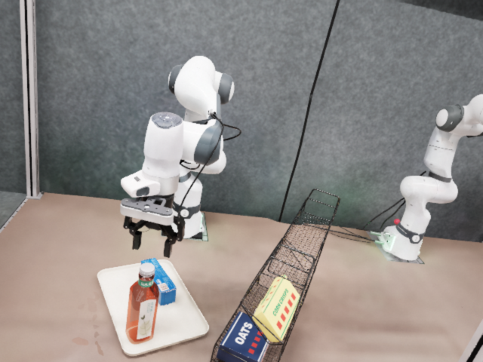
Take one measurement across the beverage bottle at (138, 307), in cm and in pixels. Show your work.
True span: about 8.0 cm
Edge pixels: (127, 306), (156, 309)
Apparent span = sqrt((156 - 127)^2 + (309 - 306)^2) = 29 px
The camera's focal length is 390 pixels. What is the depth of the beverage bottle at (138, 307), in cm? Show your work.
Depth = focal length * true span / apparent span = 390 * 8.0 / 29 = 107.6 cm
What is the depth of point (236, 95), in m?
1.691
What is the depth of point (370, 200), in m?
2.007
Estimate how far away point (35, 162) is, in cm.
161.0
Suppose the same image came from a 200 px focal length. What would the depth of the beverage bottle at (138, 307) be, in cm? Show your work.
Depth = focal length * true span / apparent span = 200 * 8.0 / 29 = 55.2 cm
